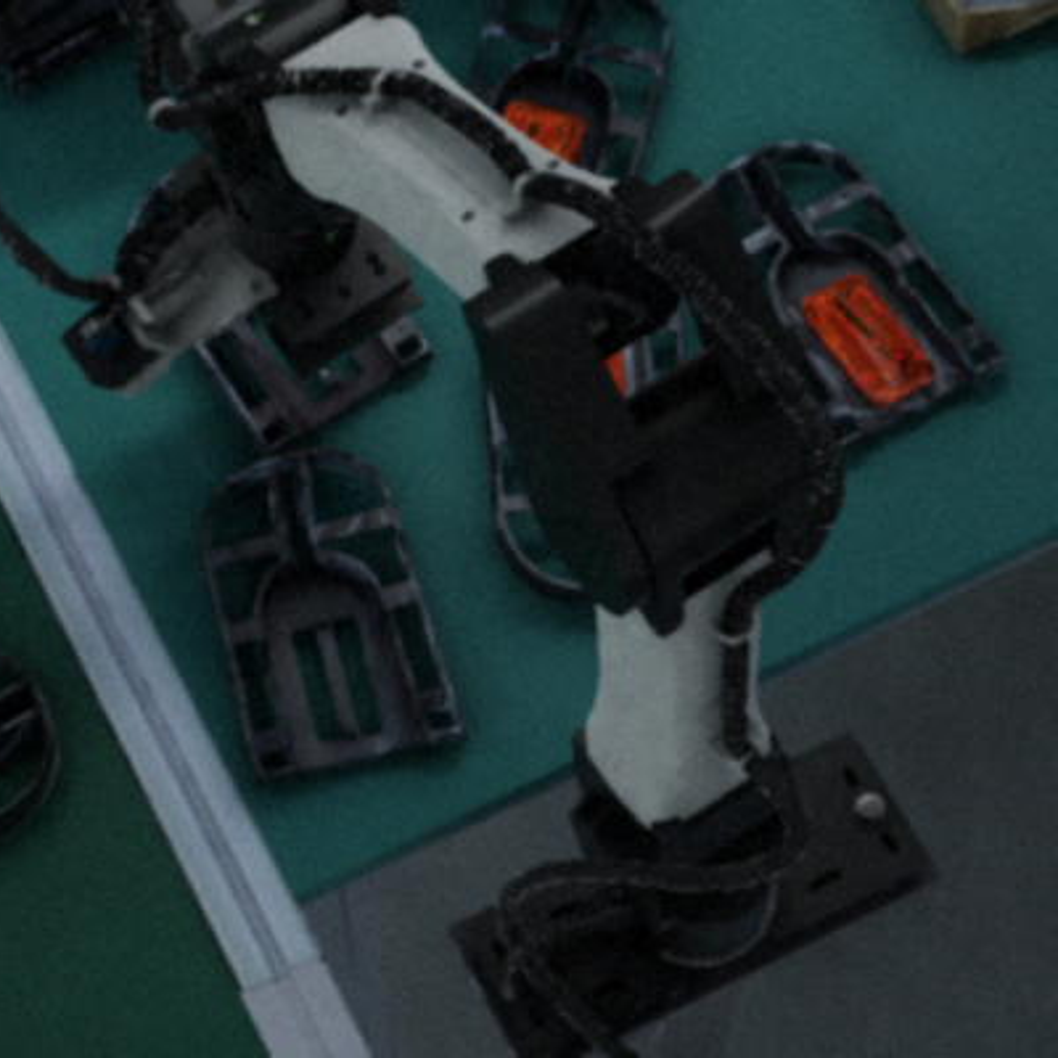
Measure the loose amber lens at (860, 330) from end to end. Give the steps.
Actual size ~ 7.0 cm
Opposite edges: (826, 285), (909, 393)
Size in the image = sqrt((909 - 826)**2 + (393 - 285)**2) = 136 px
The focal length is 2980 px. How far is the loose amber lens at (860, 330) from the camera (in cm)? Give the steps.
Distance = focal length * actual size / size in the image = 2980 * 7.0 / 136 = 153.4 cm
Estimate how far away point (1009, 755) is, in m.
2.279
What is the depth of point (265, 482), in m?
1.475
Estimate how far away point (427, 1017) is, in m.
2.233
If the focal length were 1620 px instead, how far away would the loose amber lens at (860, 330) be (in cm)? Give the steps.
Distance = focal length * actual size / size in the image = 1620 * 7.0 / 136 = 83.4 cm
